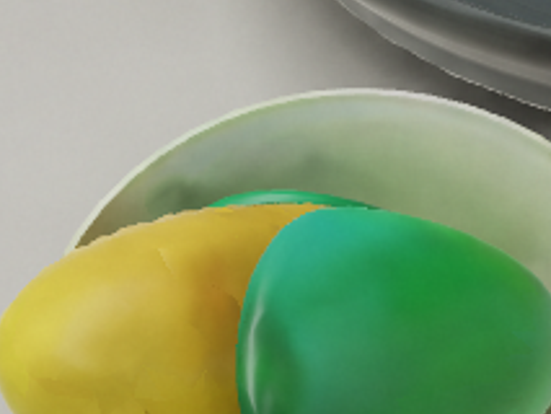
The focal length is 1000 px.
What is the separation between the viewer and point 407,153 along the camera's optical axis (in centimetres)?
14.6

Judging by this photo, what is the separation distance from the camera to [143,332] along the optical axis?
0.320 ft

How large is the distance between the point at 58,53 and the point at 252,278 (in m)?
0.148

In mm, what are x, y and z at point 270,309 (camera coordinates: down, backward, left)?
(10, -97, 1)

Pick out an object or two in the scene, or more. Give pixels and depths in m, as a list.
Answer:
- toy food [272,368]: 0.094 m

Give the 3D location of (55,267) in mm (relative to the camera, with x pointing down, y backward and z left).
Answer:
(6, -105, 23)

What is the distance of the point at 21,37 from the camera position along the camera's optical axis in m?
0.241

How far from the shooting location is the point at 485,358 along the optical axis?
112mm

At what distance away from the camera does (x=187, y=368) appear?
0.320ft

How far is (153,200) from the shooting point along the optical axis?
13.7 centimetres

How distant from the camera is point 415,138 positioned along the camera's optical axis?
0.143 meters

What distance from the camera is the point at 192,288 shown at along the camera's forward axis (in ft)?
0.330
